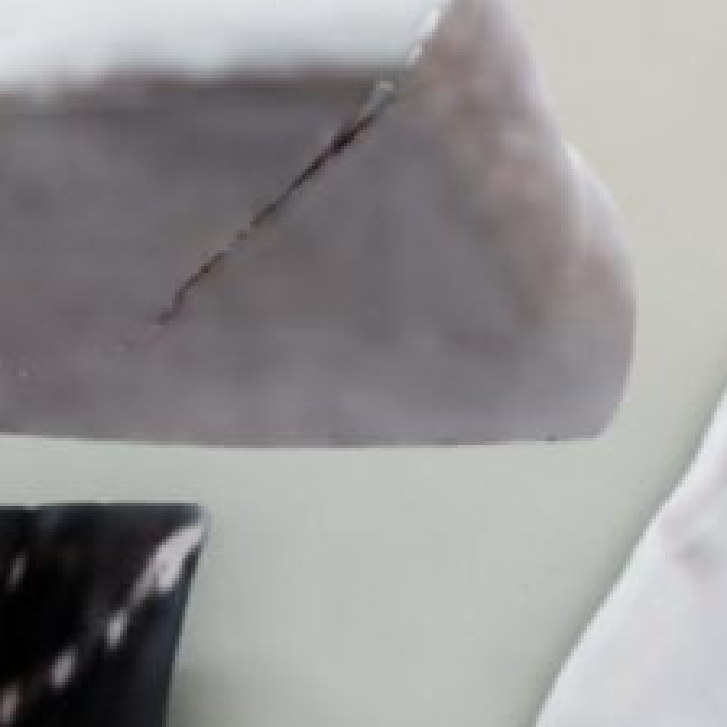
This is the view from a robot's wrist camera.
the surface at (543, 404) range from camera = 0.283 m.
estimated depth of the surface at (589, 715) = 0.410 m.
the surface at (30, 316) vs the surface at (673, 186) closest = The surface at (30, 316).
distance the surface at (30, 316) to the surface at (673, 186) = 0.284 m.
